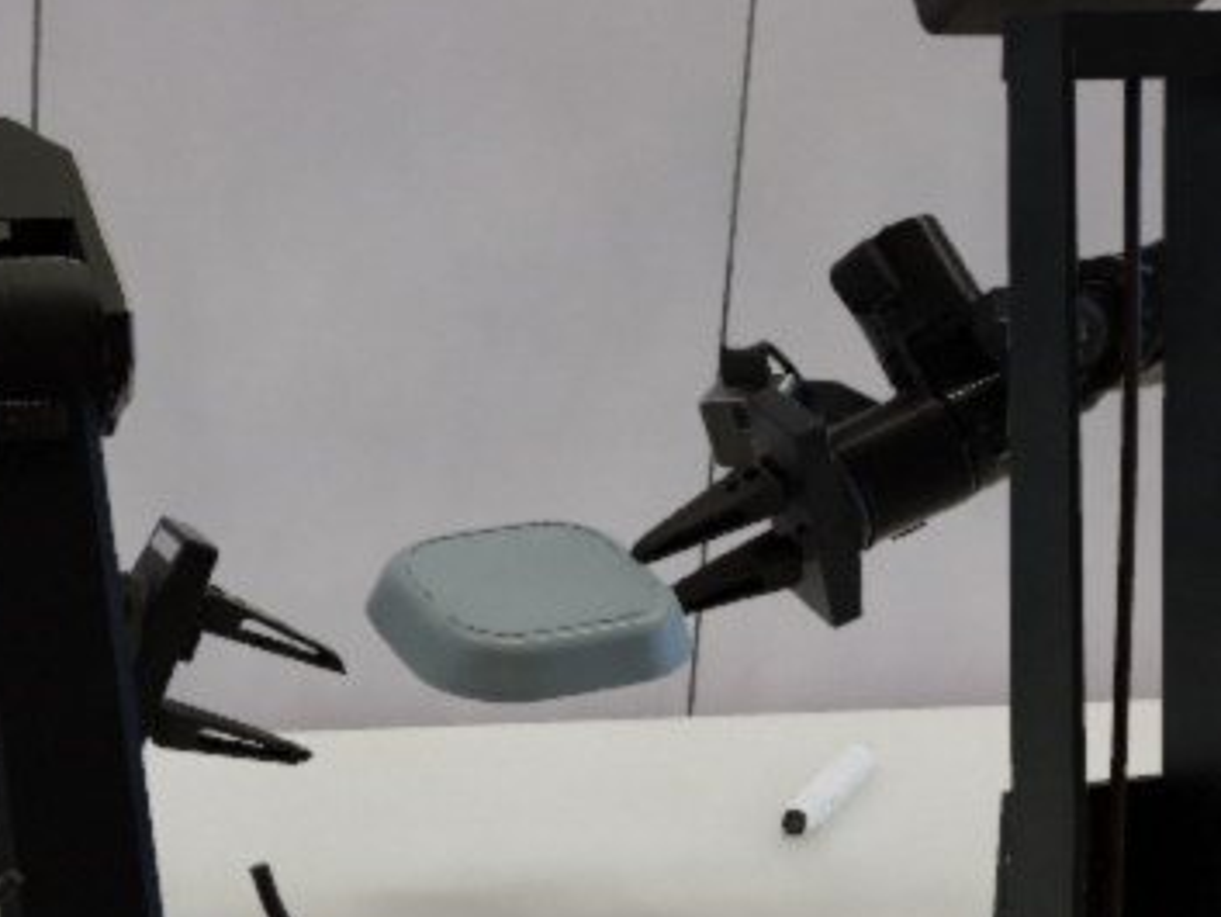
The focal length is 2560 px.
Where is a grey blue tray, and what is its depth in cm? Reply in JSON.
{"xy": [524, 621], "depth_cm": 108.6}
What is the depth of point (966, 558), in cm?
155.0
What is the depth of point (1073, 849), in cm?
79.3
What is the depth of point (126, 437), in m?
1.378
